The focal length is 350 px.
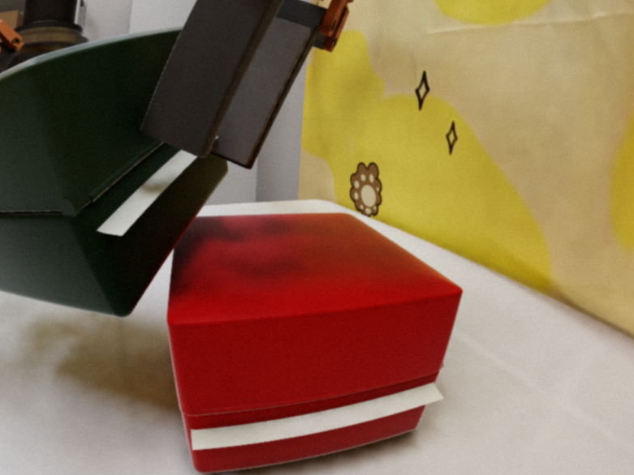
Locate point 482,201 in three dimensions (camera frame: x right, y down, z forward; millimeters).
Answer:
(185, -41, 362)

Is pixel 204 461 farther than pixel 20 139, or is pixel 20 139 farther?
pixel 204 461

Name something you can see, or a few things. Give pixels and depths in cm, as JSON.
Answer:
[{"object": "red watch box", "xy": [243, 339], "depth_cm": 9.5}, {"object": "green watch box", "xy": [71, 140], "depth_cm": 6.4}]

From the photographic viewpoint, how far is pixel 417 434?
5.69 inches

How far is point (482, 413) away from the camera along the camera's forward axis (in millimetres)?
157

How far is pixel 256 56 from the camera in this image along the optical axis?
0.127 metres

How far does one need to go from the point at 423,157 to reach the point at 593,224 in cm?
23.0

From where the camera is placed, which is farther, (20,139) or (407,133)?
(407,133)

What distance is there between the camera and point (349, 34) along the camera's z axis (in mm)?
507

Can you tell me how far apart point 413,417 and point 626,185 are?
0.249 metres

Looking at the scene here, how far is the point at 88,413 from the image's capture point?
0.126m

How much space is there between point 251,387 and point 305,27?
13.4cm

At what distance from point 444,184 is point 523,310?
0.609 ft

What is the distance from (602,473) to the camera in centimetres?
10.5

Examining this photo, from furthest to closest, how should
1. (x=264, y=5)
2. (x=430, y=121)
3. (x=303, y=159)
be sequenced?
(x=303, y=159), (x=430, y=121), (x=264, y=5)

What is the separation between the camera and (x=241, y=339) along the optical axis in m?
0.094

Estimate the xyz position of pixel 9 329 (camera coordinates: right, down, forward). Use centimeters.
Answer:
(-20.6, 6.2, 16.5)

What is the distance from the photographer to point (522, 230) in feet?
1.059
